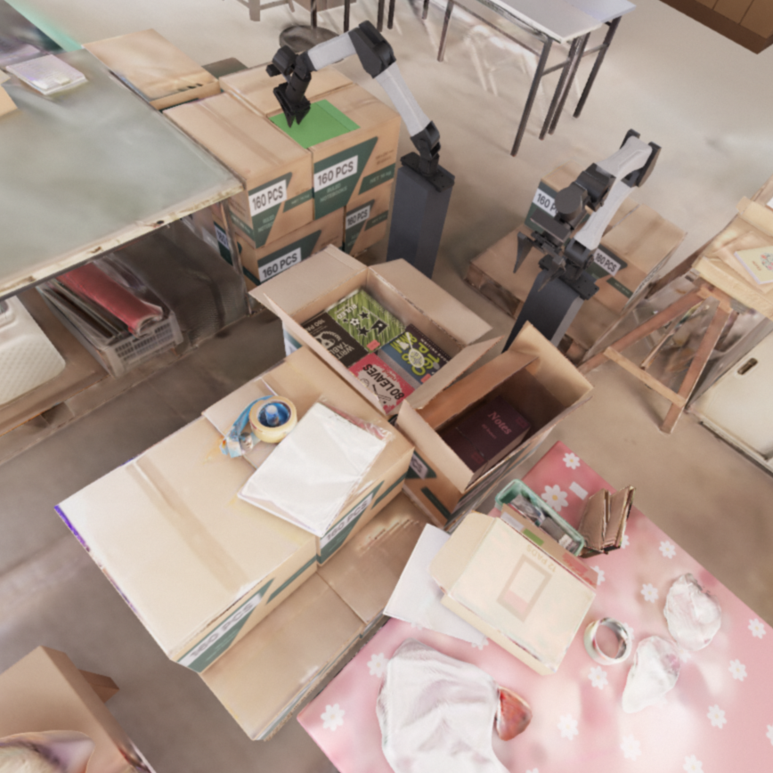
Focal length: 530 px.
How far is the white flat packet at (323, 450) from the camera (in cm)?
130.4
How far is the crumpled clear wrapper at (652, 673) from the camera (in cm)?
112.4
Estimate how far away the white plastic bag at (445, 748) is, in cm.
96.0
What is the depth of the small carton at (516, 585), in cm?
107.7
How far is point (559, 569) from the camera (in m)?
1.14
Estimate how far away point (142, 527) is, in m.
1.14
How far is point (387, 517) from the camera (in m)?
1.57
